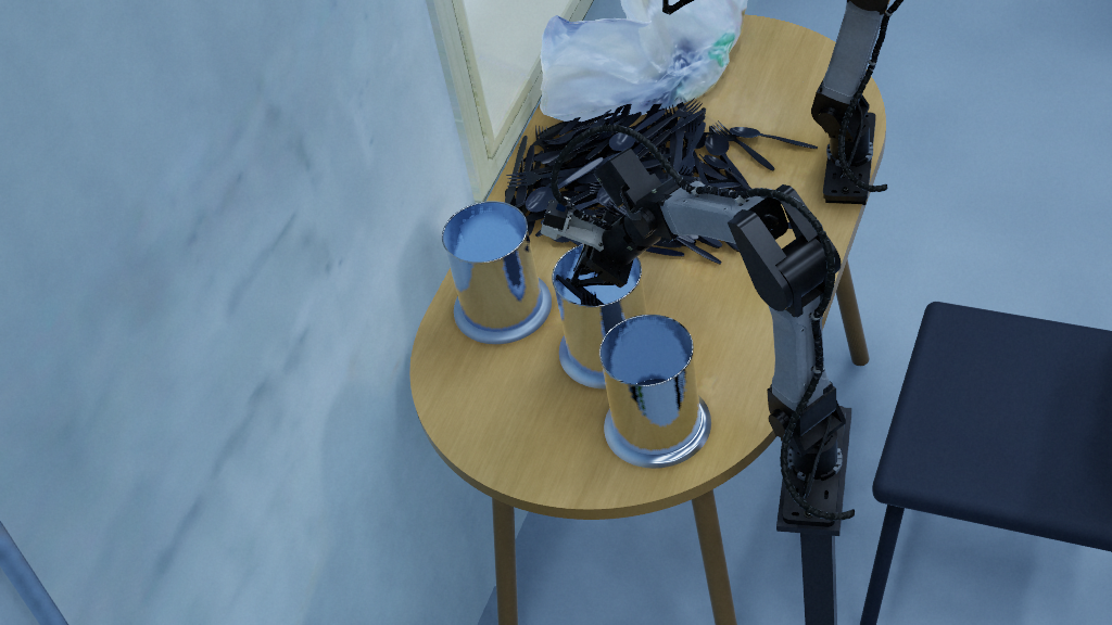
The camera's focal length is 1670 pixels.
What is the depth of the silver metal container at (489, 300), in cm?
254.6
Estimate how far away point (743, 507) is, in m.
3.19
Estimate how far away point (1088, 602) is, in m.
2.95
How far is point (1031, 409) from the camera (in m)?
2.68
